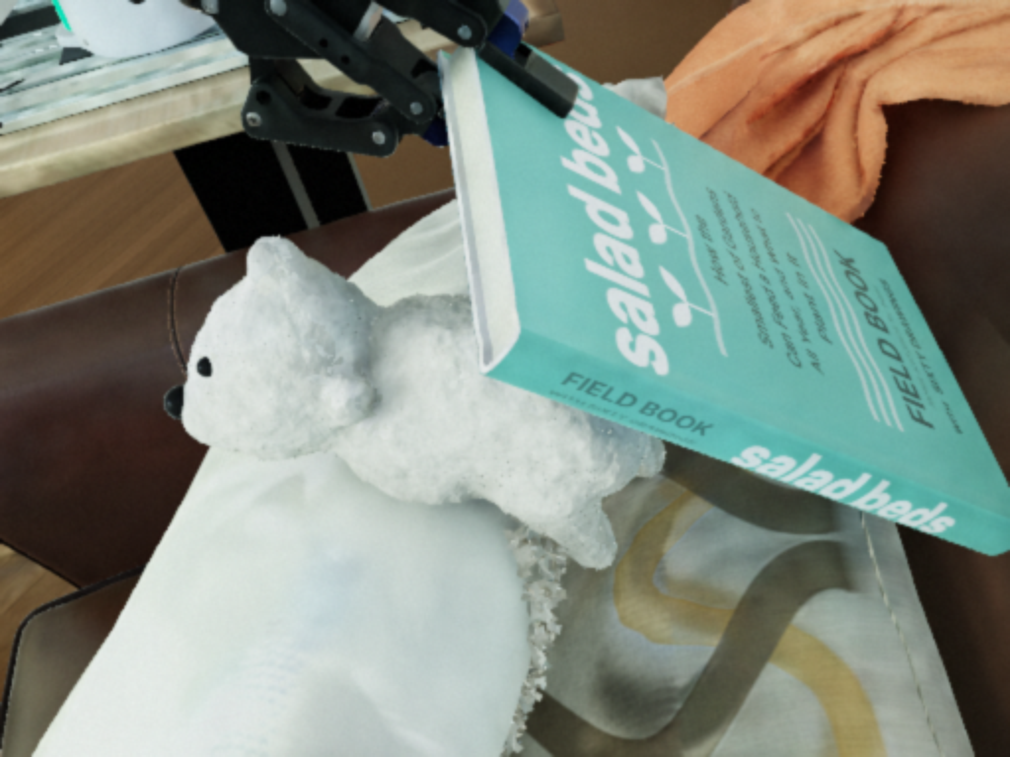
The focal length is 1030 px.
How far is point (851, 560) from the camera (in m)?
0.425
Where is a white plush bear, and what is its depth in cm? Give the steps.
Location: (354, 371)
Edge pixels: (203, 326), (655, 474)
Size in the image = sqrt((655 - 203)^2 + (474 - 326)^2) = 476 px
Real size: about 18.5 cm
Depth = focal length * real size / size in the image = 1030 * 18.5 / 476 = 40.0 cm
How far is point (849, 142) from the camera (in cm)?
53.9
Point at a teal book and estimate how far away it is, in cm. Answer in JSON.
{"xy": [655, 251], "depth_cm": 34.4}
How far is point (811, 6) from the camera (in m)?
0.573
